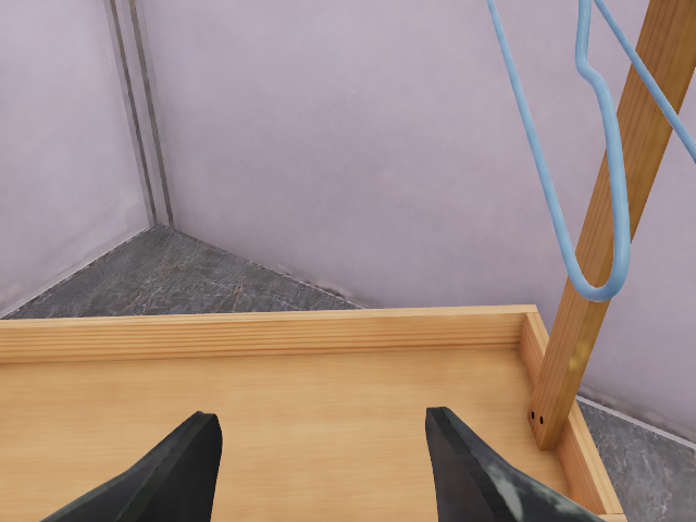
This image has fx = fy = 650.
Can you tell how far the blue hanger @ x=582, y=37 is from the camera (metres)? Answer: 0.20 m
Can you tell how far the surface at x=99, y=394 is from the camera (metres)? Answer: 0.59 m
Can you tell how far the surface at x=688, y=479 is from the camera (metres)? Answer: 0.53 m
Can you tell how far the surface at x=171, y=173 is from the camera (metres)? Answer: 0.85 m
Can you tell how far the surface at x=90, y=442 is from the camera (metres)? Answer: 0.55 m
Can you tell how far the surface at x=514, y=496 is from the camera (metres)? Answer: 0.09 m
